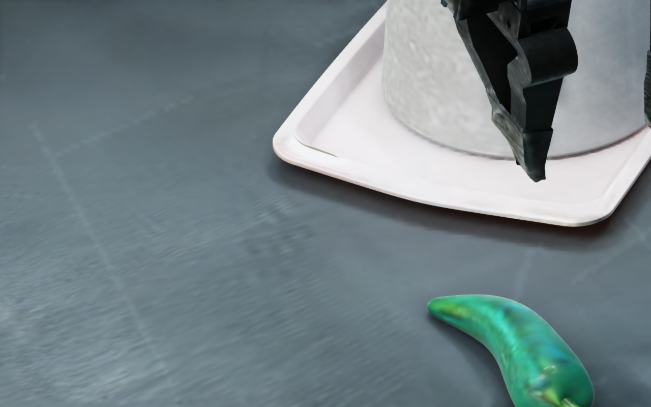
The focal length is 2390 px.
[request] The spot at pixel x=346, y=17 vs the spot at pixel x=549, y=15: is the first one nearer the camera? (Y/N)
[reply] N
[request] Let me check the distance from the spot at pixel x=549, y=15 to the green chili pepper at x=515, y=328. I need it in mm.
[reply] approx. 139 millimeters
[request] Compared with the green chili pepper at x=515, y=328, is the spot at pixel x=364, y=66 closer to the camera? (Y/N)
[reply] N
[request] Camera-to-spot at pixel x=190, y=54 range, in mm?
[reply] approx. 1083 millimeters
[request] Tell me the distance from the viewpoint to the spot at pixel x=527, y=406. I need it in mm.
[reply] approx. 838 millimeters
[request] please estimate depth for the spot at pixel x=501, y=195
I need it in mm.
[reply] approx. 959 millimeters
